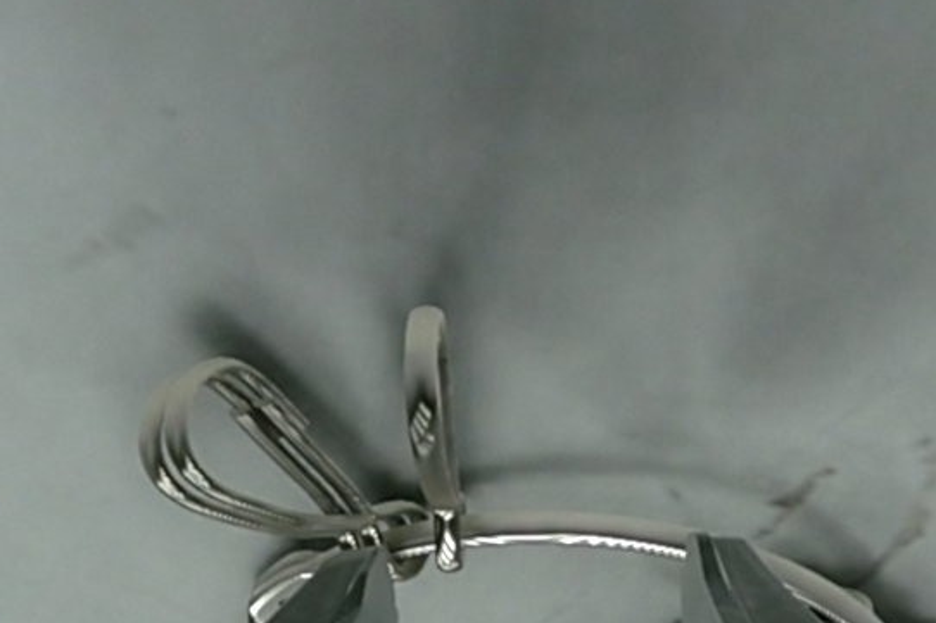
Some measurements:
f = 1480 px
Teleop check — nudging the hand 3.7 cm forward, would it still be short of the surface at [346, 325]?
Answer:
No
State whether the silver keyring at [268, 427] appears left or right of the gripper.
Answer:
Left
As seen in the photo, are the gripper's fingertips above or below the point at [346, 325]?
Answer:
Below
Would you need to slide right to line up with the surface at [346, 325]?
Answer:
No
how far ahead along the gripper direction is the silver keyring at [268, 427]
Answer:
1.2 cm
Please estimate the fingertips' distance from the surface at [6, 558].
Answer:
6.8 cm
